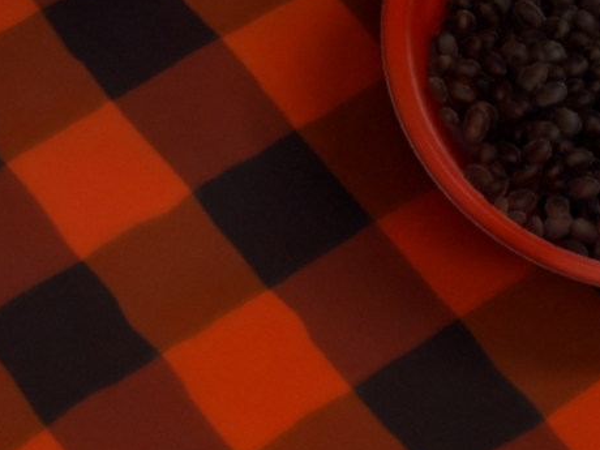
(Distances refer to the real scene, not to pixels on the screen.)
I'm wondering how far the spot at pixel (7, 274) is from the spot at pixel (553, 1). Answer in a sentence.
As the crow flies, the spot at pixel (553, 1) to the spot at pixel (7, 274) is 192 mm.
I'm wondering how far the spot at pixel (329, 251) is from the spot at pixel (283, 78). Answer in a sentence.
As the crow flies, the spot at pixel (283, 78) to the spot at pixel (329, 251) is 62 mm.
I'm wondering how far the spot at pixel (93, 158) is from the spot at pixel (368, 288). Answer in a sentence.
As the crow flies, the spot at pixel (368, 288) to the spot at pixel (93, 158) is 98 mm.
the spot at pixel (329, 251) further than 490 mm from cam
yep
